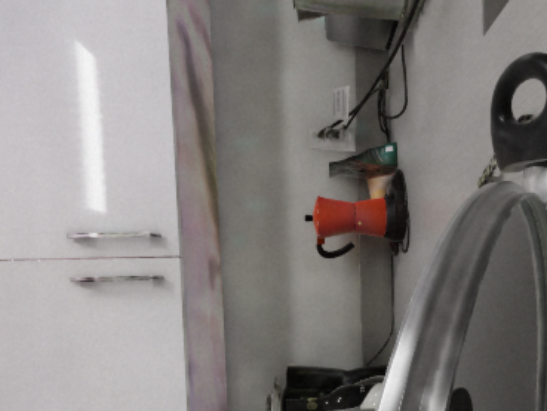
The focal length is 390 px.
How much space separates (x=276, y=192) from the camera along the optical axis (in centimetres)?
116.5

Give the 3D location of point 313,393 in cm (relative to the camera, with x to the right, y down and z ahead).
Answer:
(10.5, 48.1, 90.8)

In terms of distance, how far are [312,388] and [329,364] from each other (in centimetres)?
14.7

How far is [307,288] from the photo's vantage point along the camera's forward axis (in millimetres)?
1108

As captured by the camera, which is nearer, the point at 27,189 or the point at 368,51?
the point at 27,189

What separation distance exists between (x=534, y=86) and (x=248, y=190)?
0.876m

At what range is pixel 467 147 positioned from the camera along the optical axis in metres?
0.529

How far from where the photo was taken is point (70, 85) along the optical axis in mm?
899

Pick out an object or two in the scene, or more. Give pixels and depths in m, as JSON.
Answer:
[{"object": "cabinet door", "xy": [67, 92], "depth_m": 0.897}, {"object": "red moka pot", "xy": [346, 217], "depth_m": 0.936}]

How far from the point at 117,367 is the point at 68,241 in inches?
10.17

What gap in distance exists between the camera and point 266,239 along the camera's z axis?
1146 mm

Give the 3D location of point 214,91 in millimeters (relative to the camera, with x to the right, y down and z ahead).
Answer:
(-133, -292, 1233)

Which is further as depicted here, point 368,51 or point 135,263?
point 368,51

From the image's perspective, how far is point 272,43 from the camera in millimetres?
1236

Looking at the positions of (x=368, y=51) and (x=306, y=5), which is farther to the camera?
(x=368, y=51)

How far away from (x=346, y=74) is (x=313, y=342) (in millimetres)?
780

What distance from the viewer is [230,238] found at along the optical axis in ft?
3.805

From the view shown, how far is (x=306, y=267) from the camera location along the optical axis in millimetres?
1118
